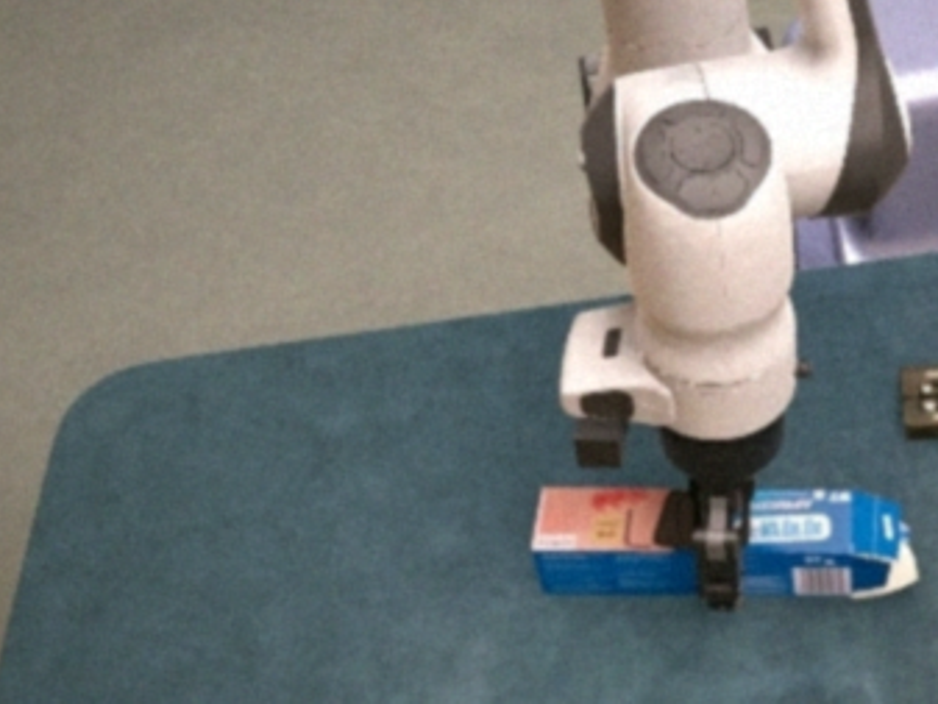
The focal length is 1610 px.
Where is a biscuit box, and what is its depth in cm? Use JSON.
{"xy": [580, 544], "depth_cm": 101.0}
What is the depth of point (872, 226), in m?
1.42
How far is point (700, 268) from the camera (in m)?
0.79
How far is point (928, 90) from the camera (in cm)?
133.2
